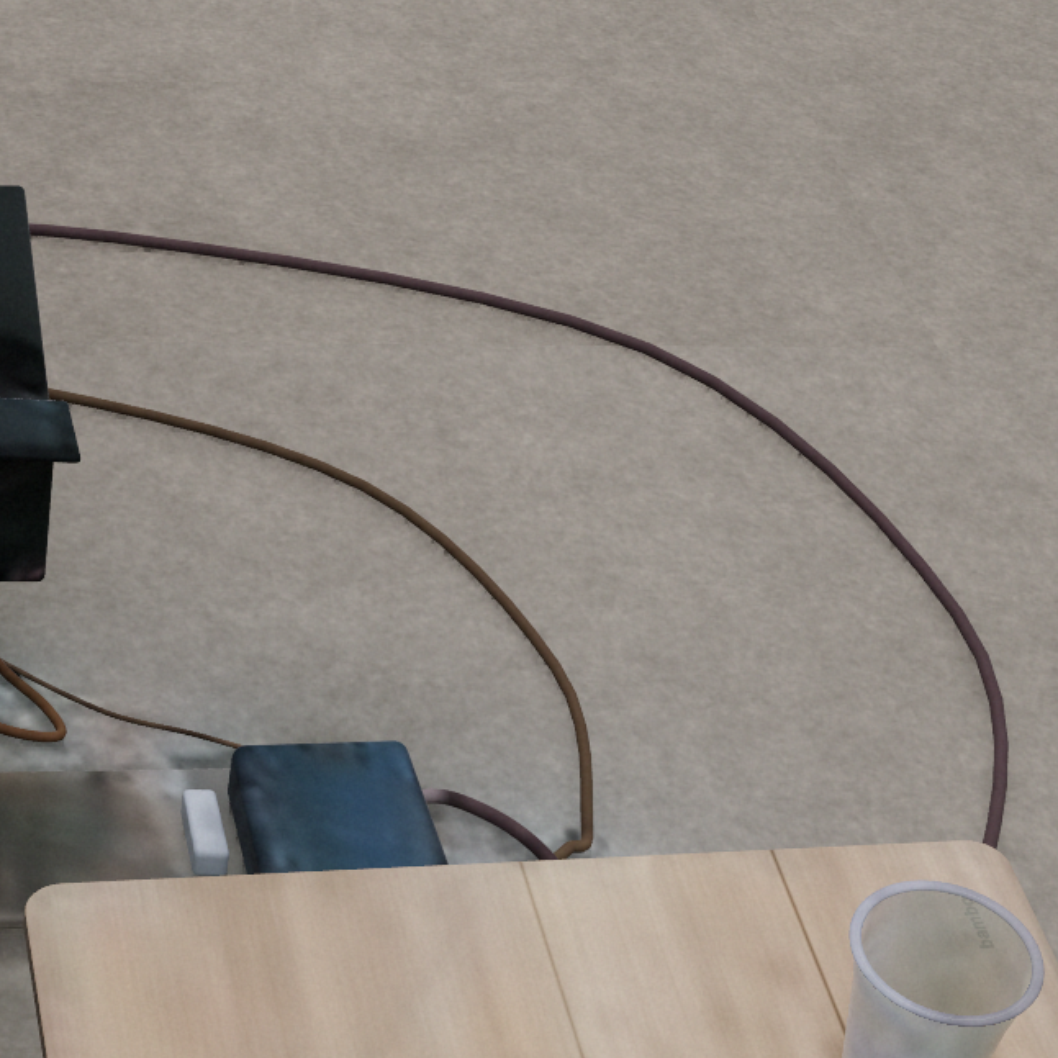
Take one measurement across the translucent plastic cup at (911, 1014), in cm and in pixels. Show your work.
True span ≈ 8.8 cm
Opposite edges: (848, 1010), (1011, 1021)
Span in the image = √((1011 − 848)² + (1021 − 1010)²) = 163 px
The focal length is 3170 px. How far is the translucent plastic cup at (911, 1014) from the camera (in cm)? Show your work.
Depth = focal length × true span ÷ span in the image = 3170 × 8.8 ÷ 163 = 171.1 cm
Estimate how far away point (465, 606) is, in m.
2.76
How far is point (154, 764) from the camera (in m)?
2.57
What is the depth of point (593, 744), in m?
2.64
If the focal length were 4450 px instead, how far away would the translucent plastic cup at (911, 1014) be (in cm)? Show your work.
Depth = focal length × true span ÷ span in the image = 4450 × 8.8 ÷ 163 = 240.2 cm
